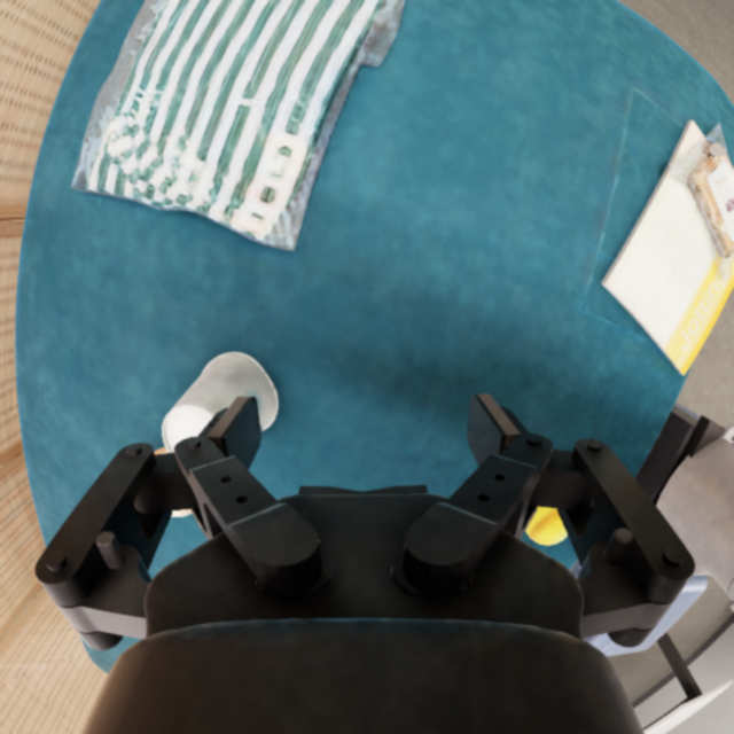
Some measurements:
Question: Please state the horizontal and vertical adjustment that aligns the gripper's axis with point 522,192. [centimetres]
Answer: 12.1 to the right; 11.5 up

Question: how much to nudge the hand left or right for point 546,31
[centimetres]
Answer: 15.4 to the right

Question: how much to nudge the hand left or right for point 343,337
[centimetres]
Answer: 1.6 to the left

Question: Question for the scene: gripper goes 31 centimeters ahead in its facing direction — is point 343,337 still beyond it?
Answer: No

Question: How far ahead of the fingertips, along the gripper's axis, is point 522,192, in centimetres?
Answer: 13.7

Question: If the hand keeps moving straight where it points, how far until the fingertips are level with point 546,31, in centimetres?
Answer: 13.8

